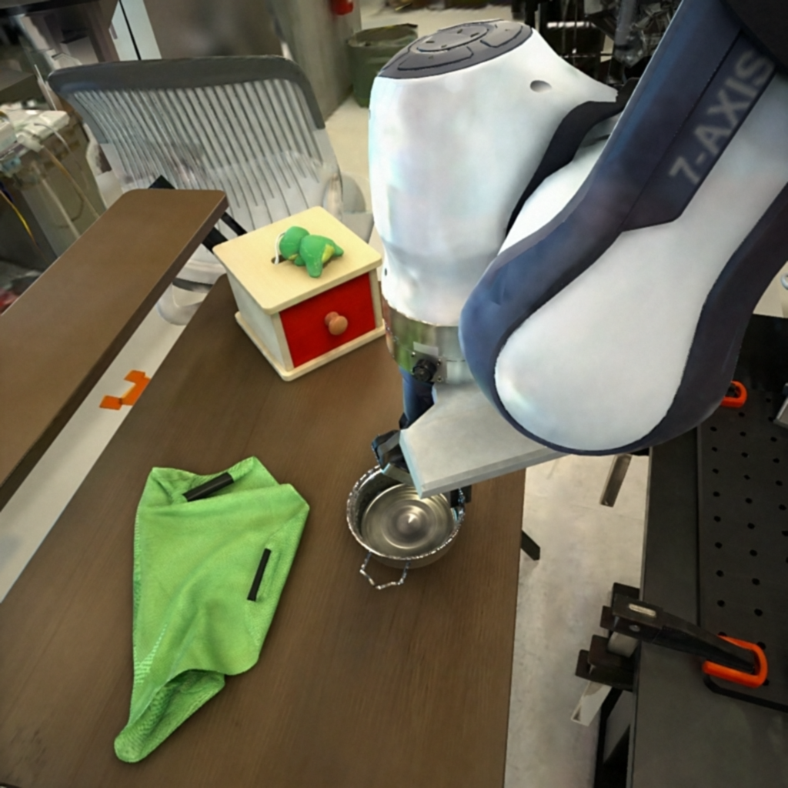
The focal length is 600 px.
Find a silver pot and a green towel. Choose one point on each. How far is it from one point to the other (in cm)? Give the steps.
Silver pot: pixel (400, 543), depth ≈ 51.4 cm
Green towel: pixel (248, 539), depth ≈ 54.8 cm
Gap across the image ≈ 13.8 cm
Depth gap = 54.8 − 51.4 = 3.4 cm
Straight-line distance = √(gap across the image² + depth gap²) = √(13.8² + 3.4²) = 14.2 cm
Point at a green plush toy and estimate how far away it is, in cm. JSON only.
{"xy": [296, 237], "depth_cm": 65.6}
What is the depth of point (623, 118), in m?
0.172
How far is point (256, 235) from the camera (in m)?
0.723
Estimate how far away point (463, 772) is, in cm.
41.9
